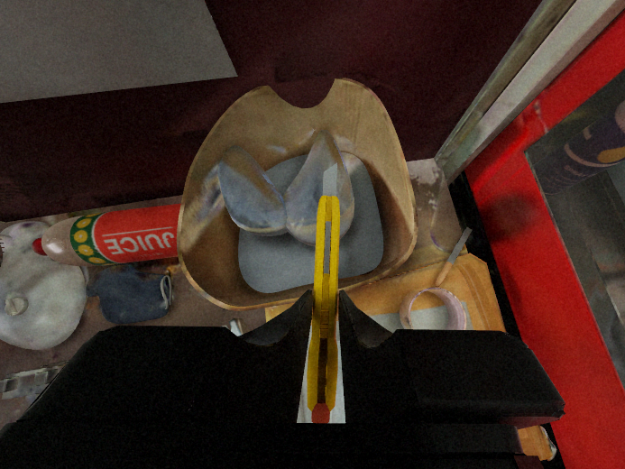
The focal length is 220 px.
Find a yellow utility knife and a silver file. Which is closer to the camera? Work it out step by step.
Yellow utility knife: at (325, 360), depth ≈ 14.3 cm
Silver file: at (453, 257), depth ≈ 39.5 cm
Depths: 14.3 < 39.5
Answer: yellow utility knife
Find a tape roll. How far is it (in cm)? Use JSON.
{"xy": [451, 301], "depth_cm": 35.2}
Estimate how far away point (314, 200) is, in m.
0.27
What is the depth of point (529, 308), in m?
0.35
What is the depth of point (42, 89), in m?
0.22
